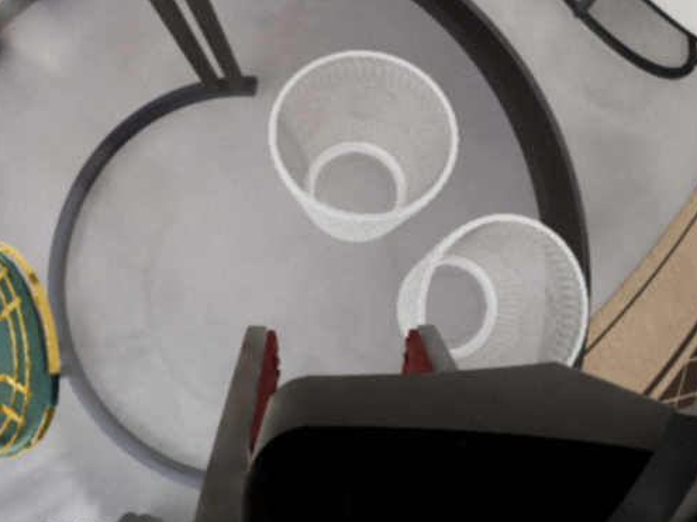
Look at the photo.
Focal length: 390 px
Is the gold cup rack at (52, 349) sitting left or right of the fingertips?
Left, judging by the image.
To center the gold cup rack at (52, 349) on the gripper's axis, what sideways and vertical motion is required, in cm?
It's 20.2 centimetres left and 9.4 centimetres down.
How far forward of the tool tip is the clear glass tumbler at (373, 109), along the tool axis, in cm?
13.0 centimetres or so.
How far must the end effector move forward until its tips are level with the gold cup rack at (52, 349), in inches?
It's 4.5 inches.
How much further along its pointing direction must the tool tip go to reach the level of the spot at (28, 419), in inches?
3.5 inches from the fingertips.
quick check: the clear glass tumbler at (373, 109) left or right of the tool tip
Right.
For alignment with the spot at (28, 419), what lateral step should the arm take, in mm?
242 millimetres left or so.
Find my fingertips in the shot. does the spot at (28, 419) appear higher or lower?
In the shot, the spot at (28, 419) appears lower than the fingertips.
